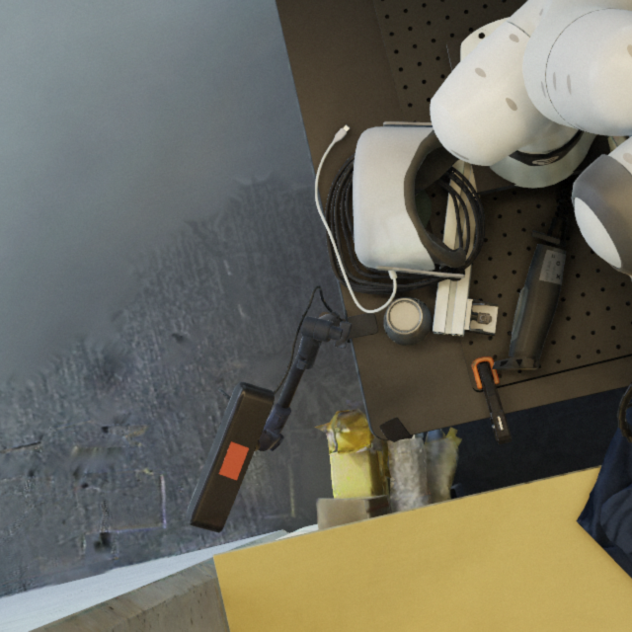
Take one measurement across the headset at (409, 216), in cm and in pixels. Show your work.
Actual size ≈ 19.5 cm
Edge pixels: (409, 122), (409, 273)
Apparent size = 273 - 122 = 151 px
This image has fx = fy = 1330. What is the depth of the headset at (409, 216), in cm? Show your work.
Distance = focal length * actual size / apparent size = 1330 * 19.5 / 151 = 171.8 cm
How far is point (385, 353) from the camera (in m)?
1.775
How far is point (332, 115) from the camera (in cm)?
182.0
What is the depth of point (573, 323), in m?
1.714
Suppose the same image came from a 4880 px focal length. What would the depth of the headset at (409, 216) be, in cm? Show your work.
Distance = focal length * actual size / apparent size = 4880 * 19.5 / 151 = 630.2 cm
